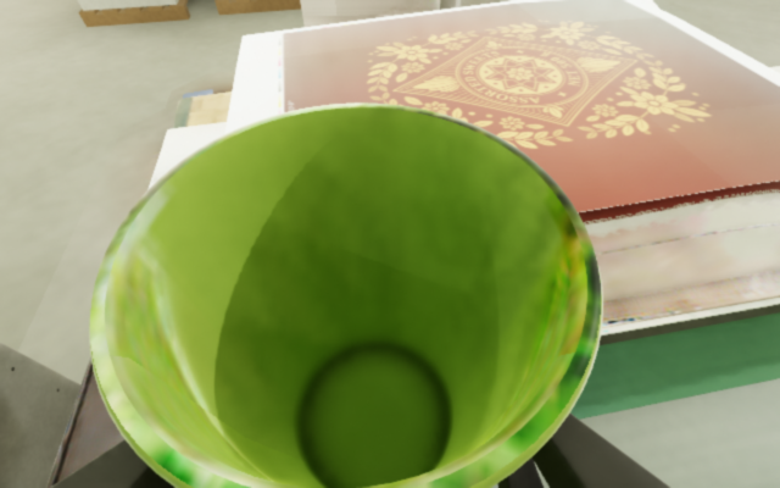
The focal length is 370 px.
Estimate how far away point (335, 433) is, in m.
0.129
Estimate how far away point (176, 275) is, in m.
0.067
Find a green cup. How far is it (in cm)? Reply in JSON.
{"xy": [366, 234], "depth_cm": 10.4}
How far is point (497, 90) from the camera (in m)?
0.345
